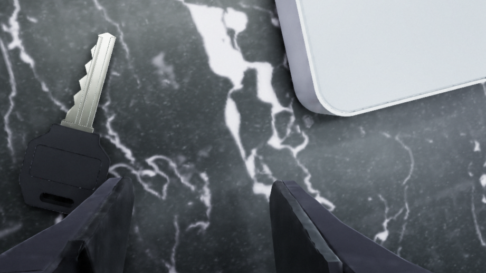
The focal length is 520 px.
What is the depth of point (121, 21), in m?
0.170
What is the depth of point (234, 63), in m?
0.177
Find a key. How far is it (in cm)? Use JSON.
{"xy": [78, 174], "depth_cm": 16.5}
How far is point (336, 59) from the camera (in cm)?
15.9
